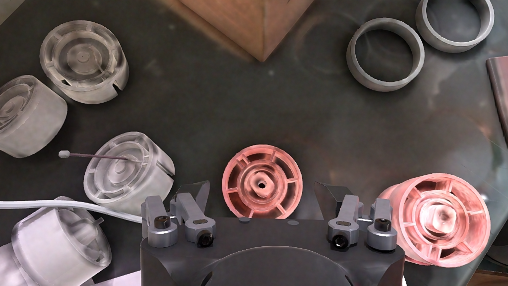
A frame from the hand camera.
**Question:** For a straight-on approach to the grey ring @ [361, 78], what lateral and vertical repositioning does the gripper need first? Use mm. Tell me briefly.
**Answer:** Just 77mm right and 72mm up.

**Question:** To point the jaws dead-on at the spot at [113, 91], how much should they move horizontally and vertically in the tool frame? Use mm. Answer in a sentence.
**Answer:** Move 110mm left and 62mm up to align with the spot at [113, 91].

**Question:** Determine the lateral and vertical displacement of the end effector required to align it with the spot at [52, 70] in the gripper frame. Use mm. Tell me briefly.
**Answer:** You'd move 146mm left and 77mm up.

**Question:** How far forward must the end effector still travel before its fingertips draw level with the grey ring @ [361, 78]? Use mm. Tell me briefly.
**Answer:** 39mm or so.

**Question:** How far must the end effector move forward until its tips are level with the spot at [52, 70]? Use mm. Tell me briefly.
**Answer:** About 18mm, forward only.

